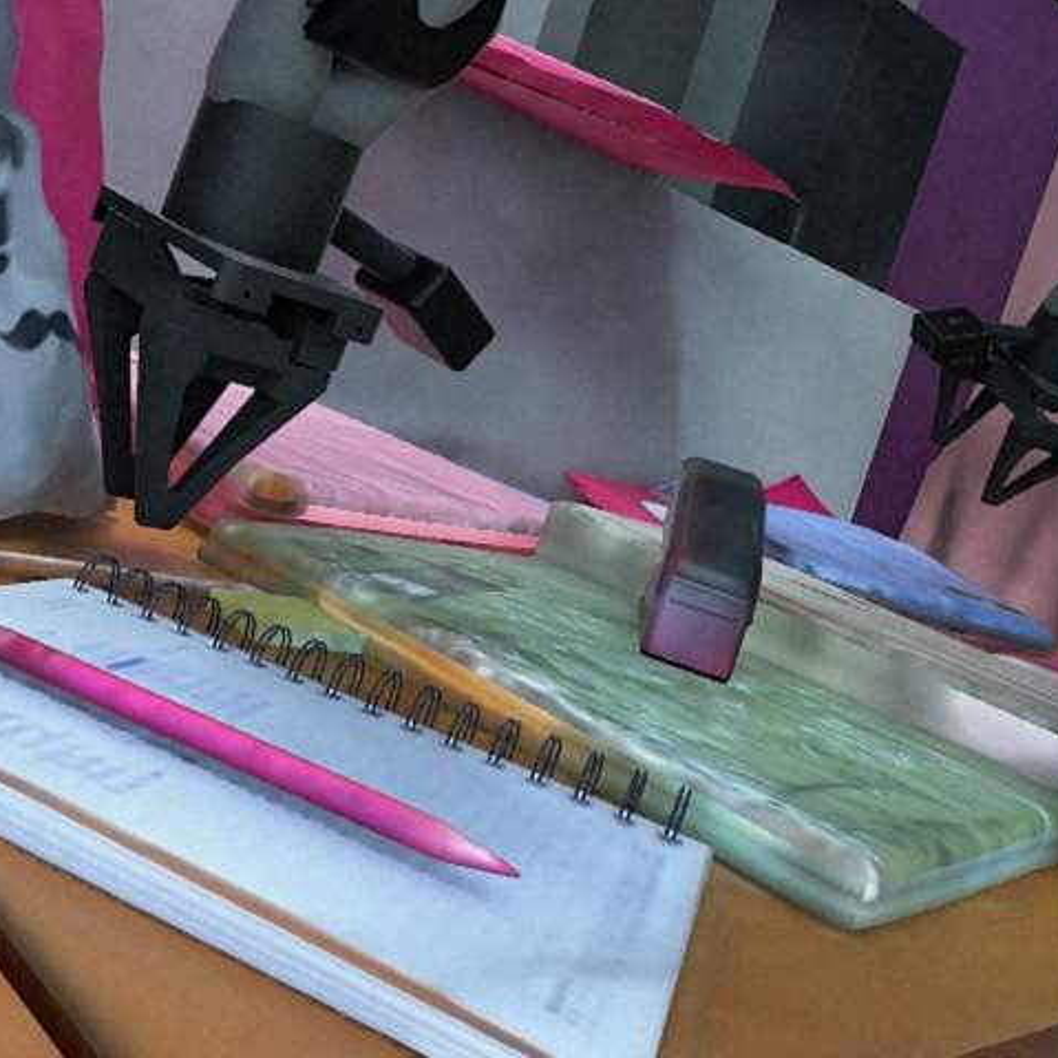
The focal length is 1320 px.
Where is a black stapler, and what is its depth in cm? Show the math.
Pixel: (699, 544)
Opposite edges: (662, 555), (759, 585)
Size in the image = √((759 - 662)² + (585 - 555)²) = 102 px
Real size ≈ 3.8 cm
Depth = focal length · real size / size in the image = 1320 · 3.8 / 102 = 49.2 cm
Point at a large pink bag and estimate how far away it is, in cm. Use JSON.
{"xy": [573, 80], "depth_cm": 91.0}
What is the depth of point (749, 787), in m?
0.389
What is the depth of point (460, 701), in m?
0.447
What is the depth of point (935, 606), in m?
1.065
